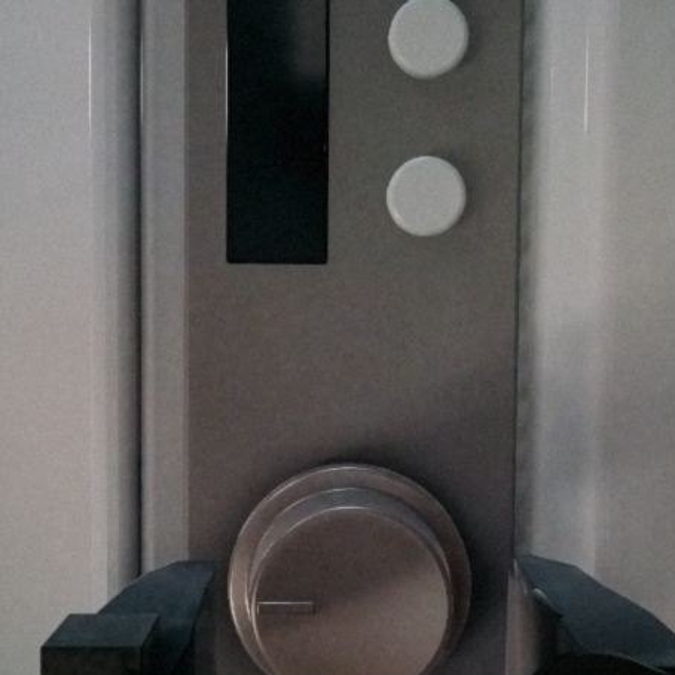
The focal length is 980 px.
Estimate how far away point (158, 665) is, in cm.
13.2
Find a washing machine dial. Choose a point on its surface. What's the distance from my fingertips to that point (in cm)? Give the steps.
Where the fingertips would meet: pixel (361, 631), depth ~ 17.6 cm
Washing machine dial: pixel (362, 570), depth ~ 18.4 cm
Ahead = object depth - fingertip depth = 18.4 - 17.6 = 0.8 cm
Right of the fingertips ~ 0.0 cm
Down from the fingertips ~ -0.9 cm
Distance = sqrt(ahead**2 + right**2 + down**2) = sqrt(0.8**2 + 0.0**2 + (-0.9)**2) = 1.2 cm
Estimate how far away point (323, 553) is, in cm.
18.4
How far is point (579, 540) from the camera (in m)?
0.192
